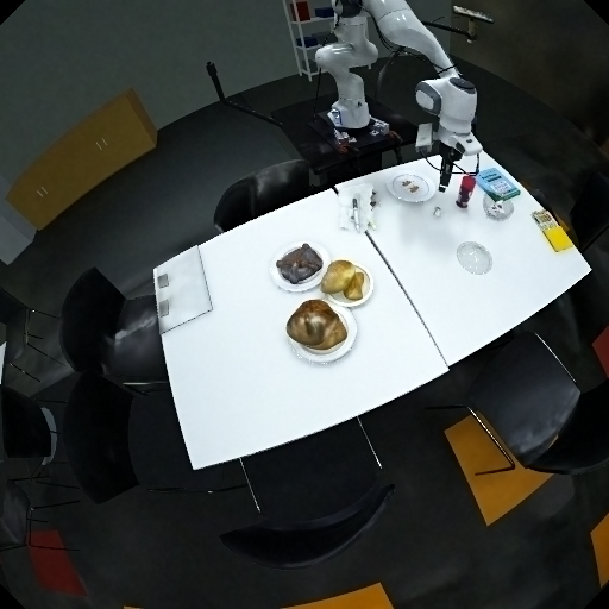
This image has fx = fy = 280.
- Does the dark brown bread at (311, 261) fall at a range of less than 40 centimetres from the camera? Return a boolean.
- False
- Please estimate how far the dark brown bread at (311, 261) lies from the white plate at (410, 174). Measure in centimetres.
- Close to 56.1 centimetres.
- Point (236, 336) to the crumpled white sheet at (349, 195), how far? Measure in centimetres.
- Roughly 61.6 centimetres in a straight line.
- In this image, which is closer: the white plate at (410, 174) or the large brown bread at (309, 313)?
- I'd say the large brown bread.
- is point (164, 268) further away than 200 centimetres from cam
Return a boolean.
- False
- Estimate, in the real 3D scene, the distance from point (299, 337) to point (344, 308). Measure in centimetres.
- About 16.3 centimetres.
